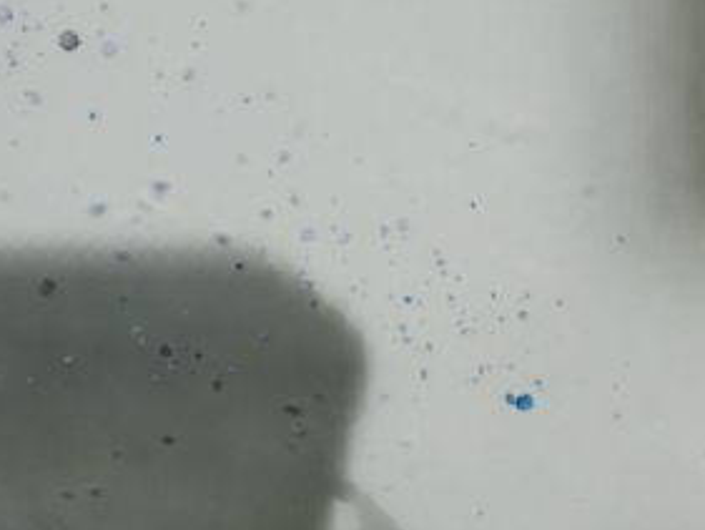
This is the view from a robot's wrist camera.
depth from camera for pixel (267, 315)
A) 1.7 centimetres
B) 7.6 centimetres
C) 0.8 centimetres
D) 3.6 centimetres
B
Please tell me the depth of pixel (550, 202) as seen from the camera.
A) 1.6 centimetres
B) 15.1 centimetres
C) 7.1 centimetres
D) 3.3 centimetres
C
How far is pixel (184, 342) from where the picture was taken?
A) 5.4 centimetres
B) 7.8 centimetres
B
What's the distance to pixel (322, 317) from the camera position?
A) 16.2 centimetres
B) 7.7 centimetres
B
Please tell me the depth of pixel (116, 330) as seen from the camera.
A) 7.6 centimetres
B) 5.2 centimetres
A
